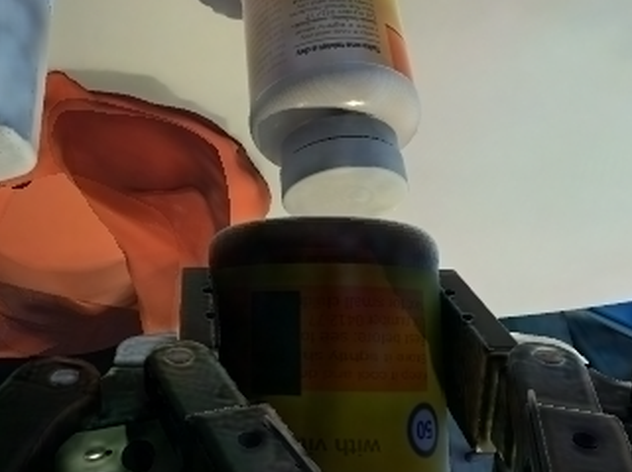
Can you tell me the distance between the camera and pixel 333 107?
22.6 centimetres

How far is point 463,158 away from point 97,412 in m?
0.334

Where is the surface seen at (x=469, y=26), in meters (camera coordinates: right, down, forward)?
(0.064, -0.089, 0.318)

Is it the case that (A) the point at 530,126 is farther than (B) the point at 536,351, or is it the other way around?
(A) the point at 530,126

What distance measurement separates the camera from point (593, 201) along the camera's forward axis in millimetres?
485

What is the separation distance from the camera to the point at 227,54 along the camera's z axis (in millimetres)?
315

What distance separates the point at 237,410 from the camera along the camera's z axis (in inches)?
4.02

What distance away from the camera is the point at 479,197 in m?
0.465

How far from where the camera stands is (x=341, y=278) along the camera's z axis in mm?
143

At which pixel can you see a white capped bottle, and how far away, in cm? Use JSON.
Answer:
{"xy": [296, 46], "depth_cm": 23.1}

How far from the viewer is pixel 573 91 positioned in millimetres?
371

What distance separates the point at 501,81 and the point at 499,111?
0.084ft

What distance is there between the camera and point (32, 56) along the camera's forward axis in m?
0.160

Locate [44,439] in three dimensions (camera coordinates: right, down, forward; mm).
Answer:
(-37, 28, 101)

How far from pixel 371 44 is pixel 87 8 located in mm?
121

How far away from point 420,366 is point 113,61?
0.219 metres

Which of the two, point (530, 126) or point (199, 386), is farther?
point (530, 126)
